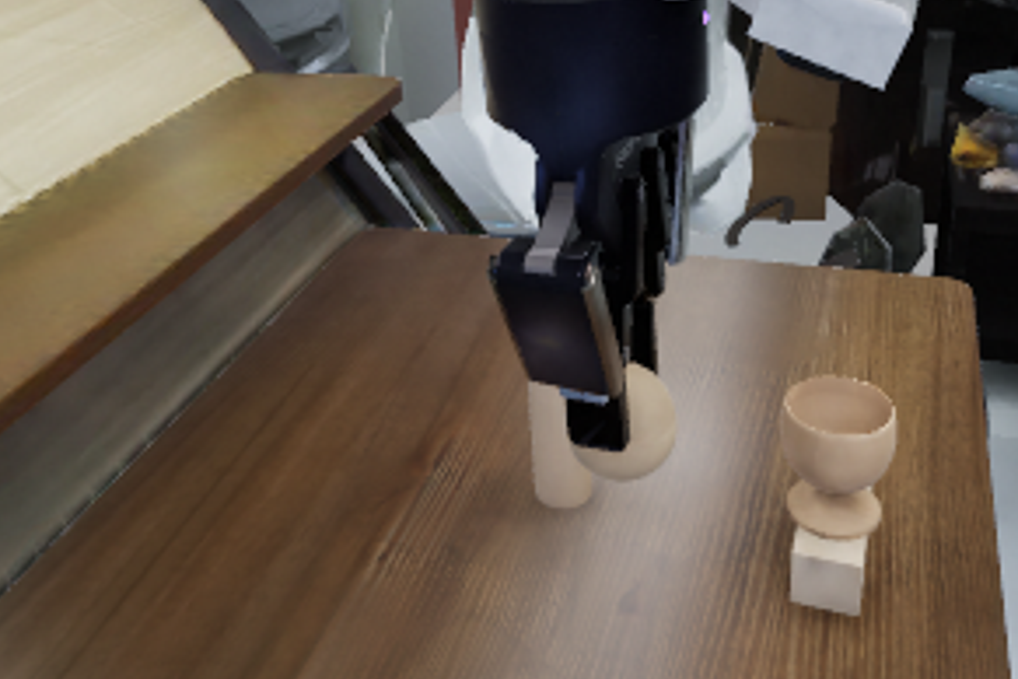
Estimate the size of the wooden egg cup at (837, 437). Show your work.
True size ~ 7.1 cm
Opposite edges: (837, 378), (837, 541)
Apparent size = 541 - 378 = 163 px
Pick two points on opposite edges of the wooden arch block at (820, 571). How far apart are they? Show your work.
True size ~ 3.0 cm
Opposite edges: (791, 568), (863, 576)
Apparent size = sqrt((863 - 791)**2 + (576 - 568)**2) = 72 px
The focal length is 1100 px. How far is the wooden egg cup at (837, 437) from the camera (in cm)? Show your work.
Distance = focal length * true size / apparent size = 1100 * 7.1 / 163 = 47.9 cm
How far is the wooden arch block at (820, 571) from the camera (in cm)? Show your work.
Distance = focal length * true size / apparent size = 1100 * 3.0 / 72 = 45.8 cm
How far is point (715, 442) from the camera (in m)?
0.600
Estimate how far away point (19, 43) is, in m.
0.734
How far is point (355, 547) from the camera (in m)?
0.547
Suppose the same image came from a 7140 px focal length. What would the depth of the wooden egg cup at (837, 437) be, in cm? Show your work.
Distance = focal length * true size / apparent size = 7140 * 7.1 / 163 = 311.0 cm
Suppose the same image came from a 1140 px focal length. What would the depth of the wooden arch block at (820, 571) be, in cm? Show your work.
Distance = focal length * true size / apparent size = 1140 * 3.0 / 72 = 47.5 cm
